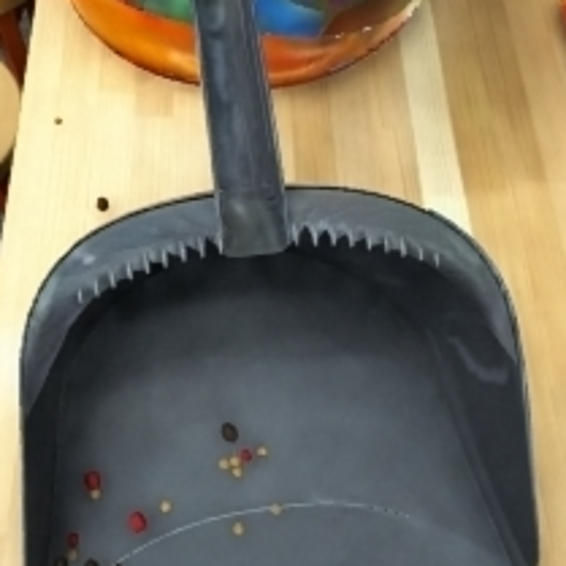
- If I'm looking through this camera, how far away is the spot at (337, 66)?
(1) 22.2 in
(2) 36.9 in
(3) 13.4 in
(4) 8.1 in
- (3)
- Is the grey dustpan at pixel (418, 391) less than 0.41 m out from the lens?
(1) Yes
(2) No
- (1)
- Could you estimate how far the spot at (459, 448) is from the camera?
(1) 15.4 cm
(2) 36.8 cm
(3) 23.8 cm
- (3)
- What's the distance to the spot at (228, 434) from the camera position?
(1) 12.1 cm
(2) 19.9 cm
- (2)
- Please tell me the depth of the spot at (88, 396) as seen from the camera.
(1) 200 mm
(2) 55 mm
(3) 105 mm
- (1)
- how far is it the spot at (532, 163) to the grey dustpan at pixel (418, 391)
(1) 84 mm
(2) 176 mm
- (2)
